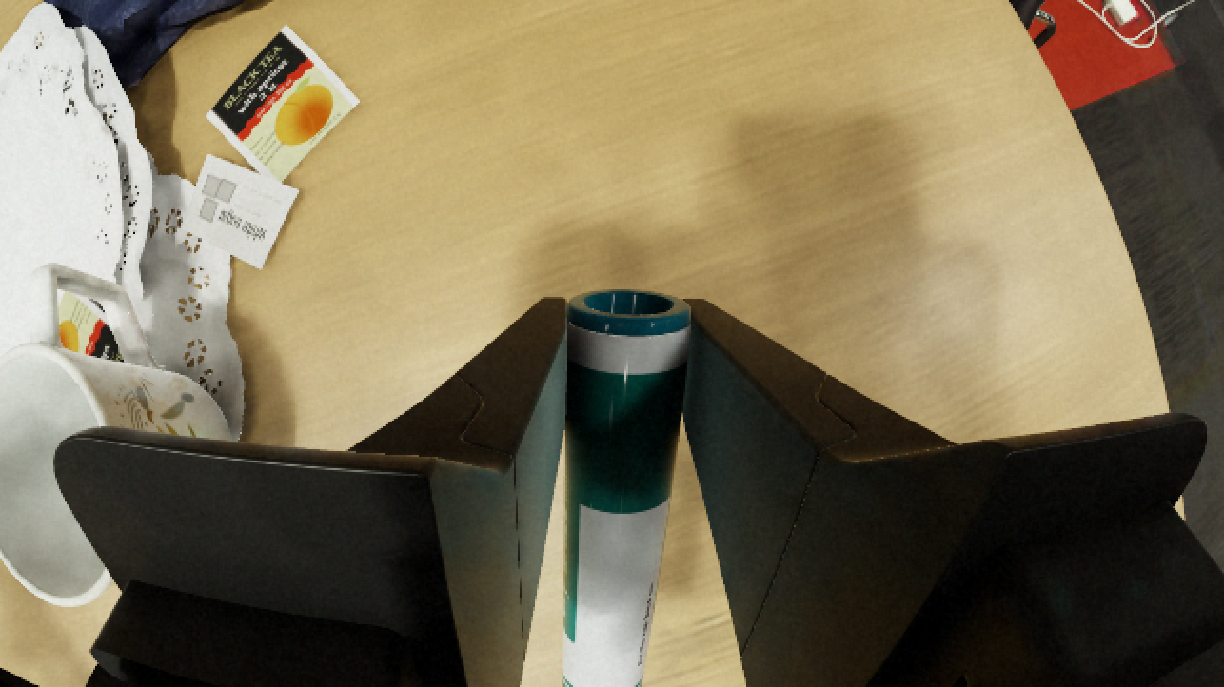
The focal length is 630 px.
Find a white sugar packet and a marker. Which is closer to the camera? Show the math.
White sugar packet: at (236, 200), depth ~ 25.4 cm
Marker: at (613, 556), depth ~ 9.5 cm
Depths: 9.5 < 25.4
Closer: marker
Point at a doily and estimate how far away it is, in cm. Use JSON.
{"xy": [33, 210], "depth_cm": 26.8}
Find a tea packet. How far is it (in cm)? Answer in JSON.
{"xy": [276, 132], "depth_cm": 25.8}
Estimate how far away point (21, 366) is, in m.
0.18
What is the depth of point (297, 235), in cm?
25.4
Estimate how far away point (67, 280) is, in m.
0.19
